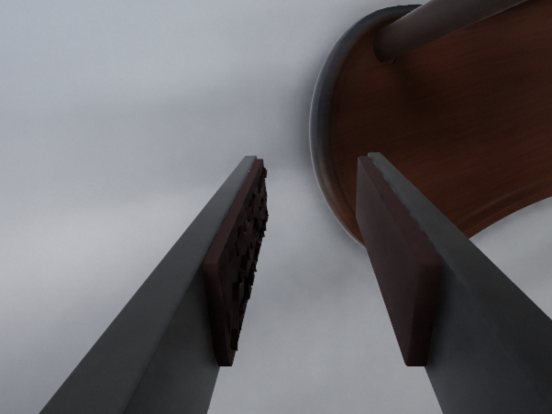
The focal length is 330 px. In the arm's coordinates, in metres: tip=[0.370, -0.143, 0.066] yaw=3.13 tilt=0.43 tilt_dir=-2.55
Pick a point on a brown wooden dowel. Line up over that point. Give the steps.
Brown wooden dowel: at (402, 35)
Where the gripper would land: (259, 172)
Error right in the picture ≈ 0.057 m
Error up in the picture ≈ 0.059 m
Picture right, in the arm's axes = (cos(yaw), sin(yaw)) = (cos(3.13), sin(3.13)) = (-1.000, 0.012)
Picture up, in the arm's axes = (-sin(yaw), cos(yaw)) = (-0.012, -1.000)
Move = error right × picture right + error up × picture up = 0.057 × (-1.000, 0.012) + 0.059 × (-0.012, -1.000) = (-0.058, -0.058) m
Target = tip + move = (0.370, -0.143) + (-0.058, -0.058) = (0.312, -0.201) m
Distance to move = √((-0.058)² + (-0.058)²) = 0.082 m
Already lined up (within 0.02 m)? 0.082 ≥ 0.02, so no
